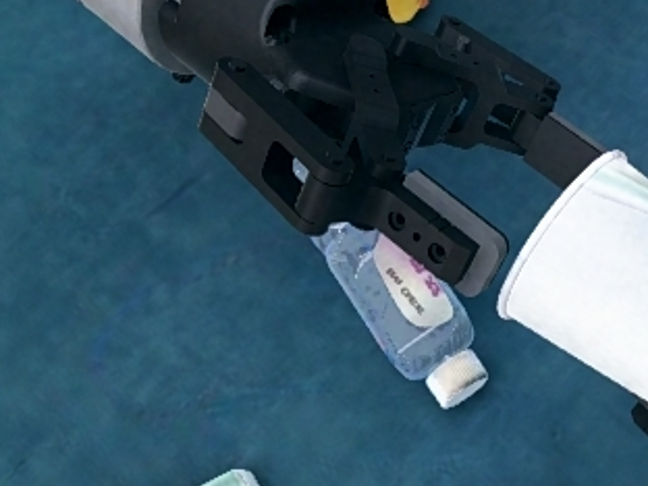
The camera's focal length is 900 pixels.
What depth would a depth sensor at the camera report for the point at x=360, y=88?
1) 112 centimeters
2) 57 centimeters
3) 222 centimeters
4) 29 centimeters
4)
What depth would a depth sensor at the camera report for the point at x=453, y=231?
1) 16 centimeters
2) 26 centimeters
2)
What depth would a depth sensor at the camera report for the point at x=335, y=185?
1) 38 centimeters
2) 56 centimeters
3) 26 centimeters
3)
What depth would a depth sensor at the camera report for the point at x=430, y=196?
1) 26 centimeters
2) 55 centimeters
1)
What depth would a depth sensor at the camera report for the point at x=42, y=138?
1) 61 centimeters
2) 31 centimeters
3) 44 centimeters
1)
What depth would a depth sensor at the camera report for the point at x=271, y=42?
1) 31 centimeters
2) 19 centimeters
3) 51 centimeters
1)
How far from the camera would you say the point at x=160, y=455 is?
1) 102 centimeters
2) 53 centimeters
2)
